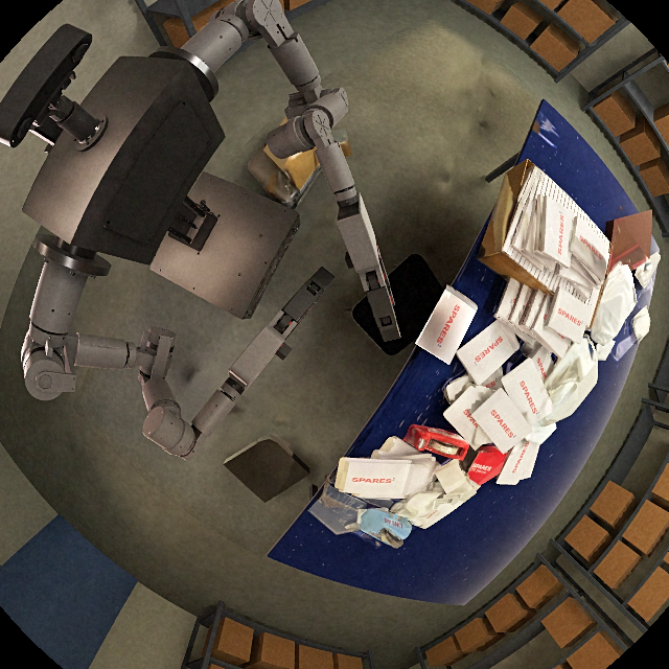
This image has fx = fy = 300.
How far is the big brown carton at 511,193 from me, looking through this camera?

Depth: 31.4 inches.

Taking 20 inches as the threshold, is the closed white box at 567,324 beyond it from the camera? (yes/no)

Yes

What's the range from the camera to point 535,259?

29.5 inches.

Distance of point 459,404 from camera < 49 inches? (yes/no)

Yes

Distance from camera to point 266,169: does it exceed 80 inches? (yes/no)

No

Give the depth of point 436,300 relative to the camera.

The camera is 52.0 inches from point 436,300.

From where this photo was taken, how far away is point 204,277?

Depth: 46.2 inches.

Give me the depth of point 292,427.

I'd say 65.6 inches.

